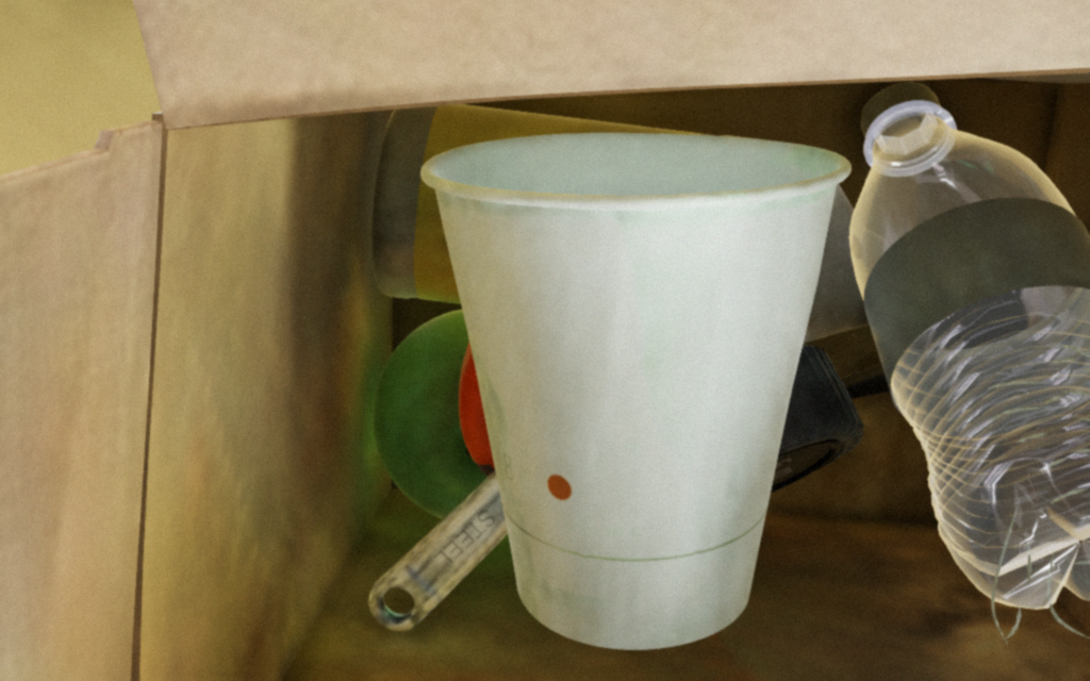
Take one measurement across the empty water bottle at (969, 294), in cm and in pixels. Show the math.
Actual size: about 12.7 cm
Opposite edges: (969, 133), (969, 578)
Apparent size = 578 - 133 = 445 px
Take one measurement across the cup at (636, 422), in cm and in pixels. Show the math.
Actual size: about 12.7 cm
Opposite edges: (636, 133), (636, 650)
Apparent size = 650 - 133 = 517 px
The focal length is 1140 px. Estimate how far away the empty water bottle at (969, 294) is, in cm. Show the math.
Distance = focal length * actual size / apparent size = 1140 * 12.7 / 445 = 32.5 cm
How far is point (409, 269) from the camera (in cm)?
35.5
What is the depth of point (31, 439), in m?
0.162
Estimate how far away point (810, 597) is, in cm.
35.8
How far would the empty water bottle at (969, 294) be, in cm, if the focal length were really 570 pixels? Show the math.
Distance = focal length * actual size / apparent size = 570 * 12.7 / 445 = 16.3 cm
